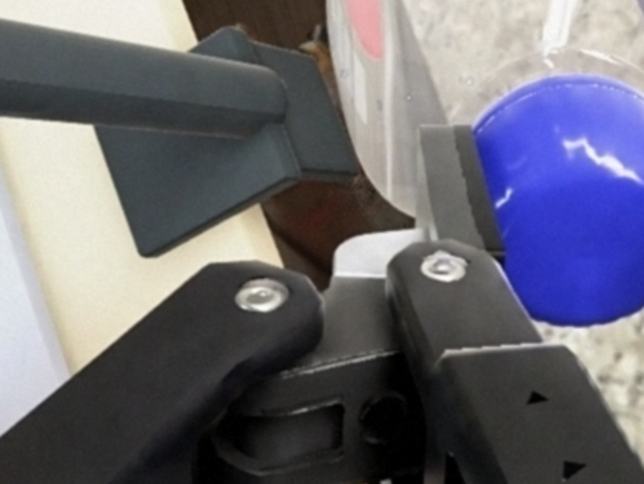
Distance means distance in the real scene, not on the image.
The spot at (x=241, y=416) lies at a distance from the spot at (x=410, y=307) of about 2.1 cm.
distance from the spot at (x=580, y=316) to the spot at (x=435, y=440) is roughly 6.4 cm
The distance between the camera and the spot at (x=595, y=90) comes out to 16.2 cm.
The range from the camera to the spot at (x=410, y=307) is 11.7 cm.
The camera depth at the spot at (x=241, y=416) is 12.4 cm.
